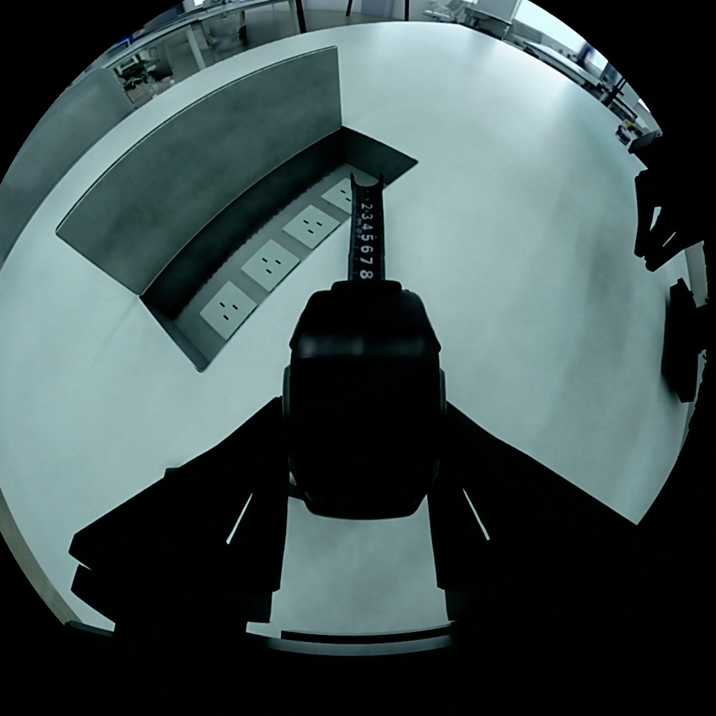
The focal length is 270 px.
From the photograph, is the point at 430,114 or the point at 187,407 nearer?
the point at 187,407

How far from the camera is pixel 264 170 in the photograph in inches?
8.61

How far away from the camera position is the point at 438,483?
0.264 ft

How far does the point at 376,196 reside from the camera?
0.177m

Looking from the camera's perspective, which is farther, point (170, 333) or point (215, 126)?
point (170, 333)

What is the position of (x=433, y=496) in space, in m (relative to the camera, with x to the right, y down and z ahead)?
(0.025, 0.045, 0.079)

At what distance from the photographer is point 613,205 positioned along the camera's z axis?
0.271 m

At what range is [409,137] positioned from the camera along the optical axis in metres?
0.247

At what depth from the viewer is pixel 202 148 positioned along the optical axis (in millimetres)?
148

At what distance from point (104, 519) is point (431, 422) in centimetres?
7.3

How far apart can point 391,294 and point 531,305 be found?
20.0 cm

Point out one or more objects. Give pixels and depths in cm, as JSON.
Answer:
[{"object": "rectangular panel", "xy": [227, 123], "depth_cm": 14.7}, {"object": "black rounded gadget", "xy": [387, 345], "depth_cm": 6.9}]

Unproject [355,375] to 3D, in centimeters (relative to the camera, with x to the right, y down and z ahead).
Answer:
(-0.1, 0.4, 6.4)

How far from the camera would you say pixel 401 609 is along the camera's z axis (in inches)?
6.09

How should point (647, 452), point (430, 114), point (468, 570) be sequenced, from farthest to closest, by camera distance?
point (430, 114), point (647, 452), point (468, 570)

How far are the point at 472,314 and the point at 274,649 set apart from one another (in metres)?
0.224

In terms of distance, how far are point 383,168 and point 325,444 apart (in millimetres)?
335

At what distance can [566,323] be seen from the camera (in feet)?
0.693
